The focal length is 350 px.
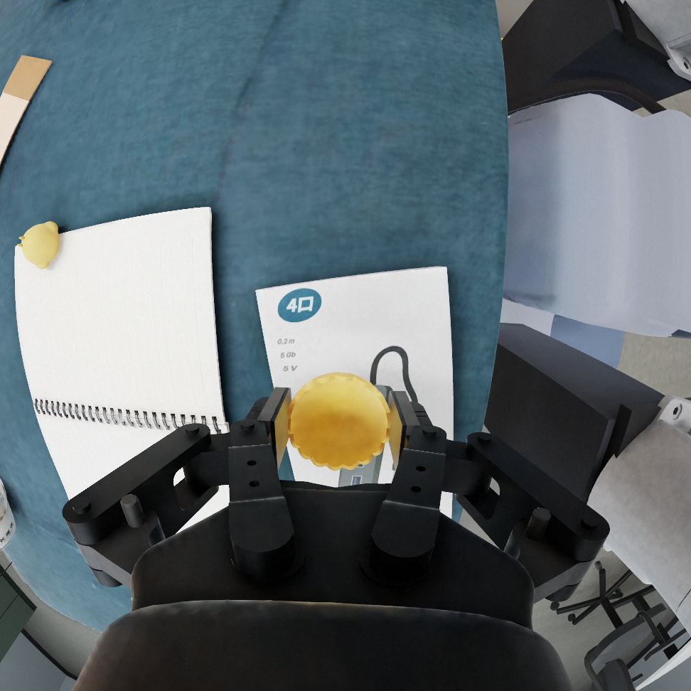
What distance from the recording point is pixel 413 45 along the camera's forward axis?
169 mm

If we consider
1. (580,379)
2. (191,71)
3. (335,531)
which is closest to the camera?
(335,531)

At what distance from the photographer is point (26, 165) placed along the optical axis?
0.603 feet

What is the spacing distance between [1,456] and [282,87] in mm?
493

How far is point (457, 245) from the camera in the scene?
20.5cm

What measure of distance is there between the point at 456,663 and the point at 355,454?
141 mm

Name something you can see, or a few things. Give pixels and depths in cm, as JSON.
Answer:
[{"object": "yellow toy eggshell", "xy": [323, 426], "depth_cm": 16.5}, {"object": "yellow toy chick", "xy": [45, 243], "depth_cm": 18.0}, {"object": "clear plastic jar", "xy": [6, 527], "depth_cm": 24.5}]

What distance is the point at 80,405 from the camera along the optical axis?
0.226 meters

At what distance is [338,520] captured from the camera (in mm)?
72

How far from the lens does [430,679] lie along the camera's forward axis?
18 millimetres

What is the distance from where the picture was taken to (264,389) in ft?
0.758

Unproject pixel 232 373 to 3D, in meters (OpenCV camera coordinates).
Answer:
(-0.077, 0.019, 0.228)

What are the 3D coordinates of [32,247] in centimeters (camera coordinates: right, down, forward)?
(-22.5, -7.1, 17.2)

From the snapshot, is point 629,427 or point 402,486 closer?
point 402,486

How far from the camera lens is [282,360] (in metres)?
0.201

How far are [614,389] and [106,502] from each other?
0.433m

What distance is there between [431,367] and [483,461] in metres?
0.108

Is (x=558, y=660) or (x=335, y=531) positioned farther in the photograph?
(x=335, y=531)
